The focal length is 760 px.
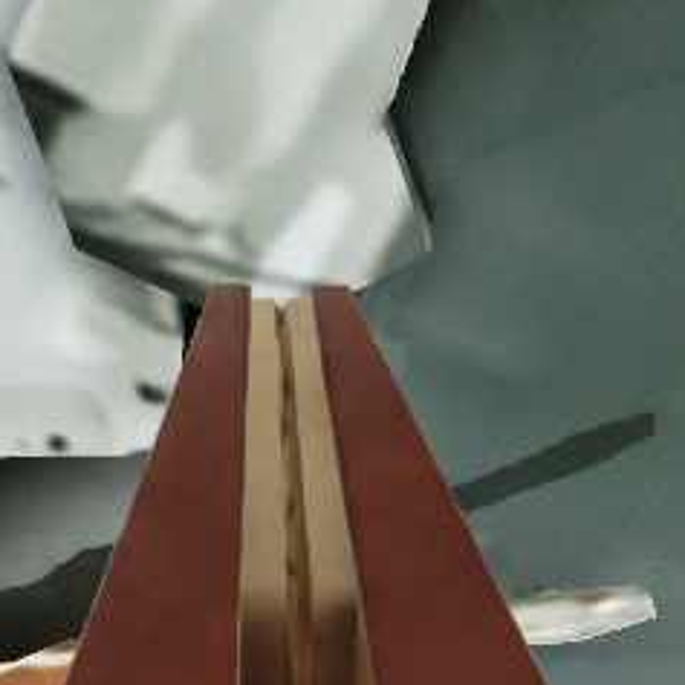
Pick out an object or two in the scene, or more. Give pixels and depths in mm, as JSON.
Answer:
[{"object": "small silvery bracket", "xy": [177, 85], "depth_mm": 104}]

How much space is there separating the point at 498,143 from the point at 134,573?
104 millimetres

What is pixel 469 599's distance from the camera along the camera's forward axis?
3.1cm

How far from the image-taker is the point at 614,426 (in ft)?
0.468

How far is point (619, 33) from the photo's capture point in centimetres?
11.8

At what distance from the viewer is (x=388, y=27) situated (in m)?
0.108

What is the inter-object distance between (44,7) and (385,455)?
8.4 centimetres

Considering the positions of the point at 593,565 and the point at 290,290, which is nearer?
the point at 290,290

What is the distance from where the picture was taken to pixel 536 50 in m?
0.118

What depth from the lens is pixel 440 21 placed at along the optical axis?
0.376ft

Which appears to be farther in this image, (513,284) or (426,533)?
(513,284)

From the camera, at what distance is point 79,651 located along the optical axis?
26 millimetres

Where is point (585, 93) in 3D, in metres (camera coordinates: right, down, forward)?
(0.034, -0.035, 0.121)

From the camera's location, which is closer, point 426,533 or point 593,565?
point 426,533

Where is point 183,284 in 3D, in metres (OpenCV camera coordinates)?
(-0.024, -0.008, 0.113)

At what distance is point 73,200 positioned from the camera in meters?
0.106

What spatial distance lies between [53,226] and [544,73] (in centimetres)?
7.5
